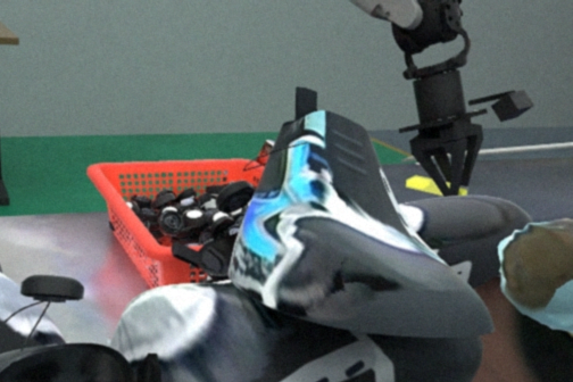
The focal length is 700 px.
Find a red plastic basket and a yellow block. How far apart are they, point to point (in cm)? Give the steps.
Red plastic basket: pixel (105, 182), depth: about 78.8 cm
Yellow block: pixel (417, 184), depth: about 91.5 cm
Offset in the image plane: about 39.1 cm
Depth offset = 91.5 - 78.8 = 12.7 cm
Straight-line distance = sqrt(offset in the image plane^2 + depth offset^2) = sqrt(39.1^2 + 12.7^2) = 41.1 cm
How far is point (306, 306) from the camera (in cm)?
36.3
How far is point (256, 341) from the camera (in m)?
0.41
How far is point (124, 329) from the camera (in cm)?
44.1
